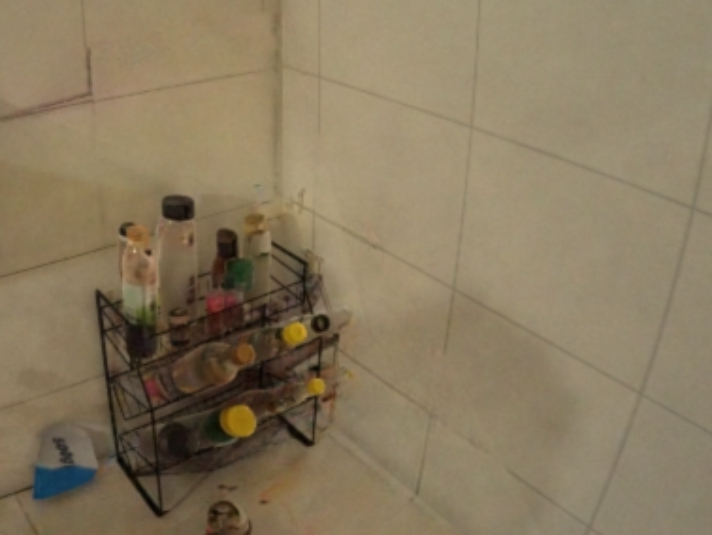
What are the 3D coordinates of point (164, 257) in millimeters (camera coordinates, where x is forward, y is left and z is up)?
(1126, 308, 14)

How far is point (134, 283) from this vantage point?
103.7 centimetres

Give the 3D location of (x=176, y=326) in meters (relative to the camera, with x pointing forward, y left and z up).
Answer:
(1.118, 0.286, -0.098)

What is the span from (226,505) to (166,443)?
0.520ft

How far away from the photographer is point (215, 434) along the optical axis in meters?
1.17

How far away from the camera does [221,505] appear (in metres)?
1.11

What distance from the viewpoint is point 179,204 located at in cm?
109.3

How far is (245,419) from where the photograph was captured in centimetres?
116.7

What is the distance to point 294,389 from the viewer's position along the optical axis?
4.157 feet

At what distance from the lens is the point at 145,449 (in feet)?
4.09

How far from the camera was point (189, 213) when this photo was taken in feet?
3.62

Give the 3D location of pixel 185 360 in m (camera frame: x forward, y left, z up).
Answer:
(1.211, 0.292, -0.166)

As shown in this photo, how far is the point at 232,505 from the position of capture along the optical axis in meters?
1.11
